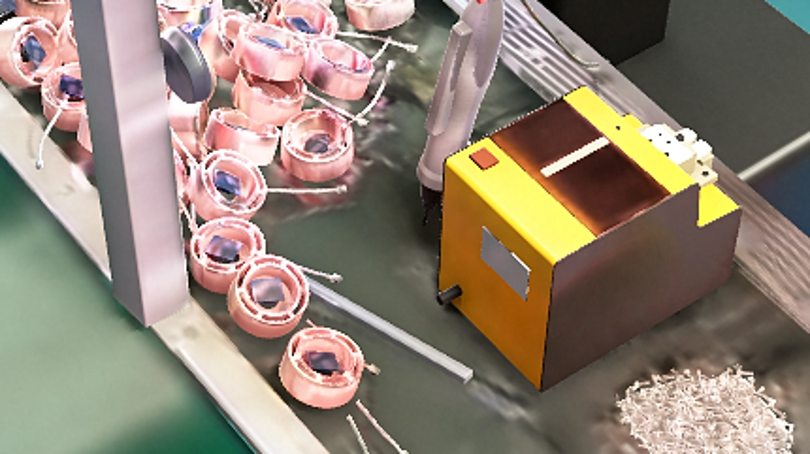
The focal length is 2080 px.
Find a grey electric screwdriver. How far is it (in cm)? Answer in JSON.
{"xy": [453, 115], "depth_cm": 146.0}
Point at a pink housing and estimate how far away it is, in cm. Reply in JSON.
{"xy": [298, 375], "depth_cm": 144.3}
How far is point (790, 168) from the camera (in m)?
2.229
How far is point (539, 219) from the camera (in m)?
1.394
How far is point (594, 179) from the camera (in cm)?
141.8
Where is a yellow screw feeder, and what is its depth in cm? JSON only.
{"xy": [534, 260], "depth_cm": 138.9}
